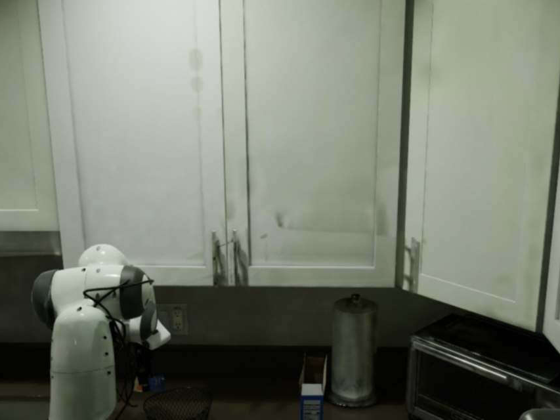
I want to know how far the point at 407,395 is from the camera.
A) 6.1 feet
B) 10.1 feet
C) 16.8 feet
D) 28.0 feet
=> A
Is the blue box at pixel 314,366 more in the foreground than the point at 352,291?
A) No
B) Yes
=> B
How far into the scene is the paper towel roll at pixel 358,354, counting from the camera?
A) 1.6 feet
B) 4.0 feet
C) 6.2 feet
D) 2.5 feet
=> C
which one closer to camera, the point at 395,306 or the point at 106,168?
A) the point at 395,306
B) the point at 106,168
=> B
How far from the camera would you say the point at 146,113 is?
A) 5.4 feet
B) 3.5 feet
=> A
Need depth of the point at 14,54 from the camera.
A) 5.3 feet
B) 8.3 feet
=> A
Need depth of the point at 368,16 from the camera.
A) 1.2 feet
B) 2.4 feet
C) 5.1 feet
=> C
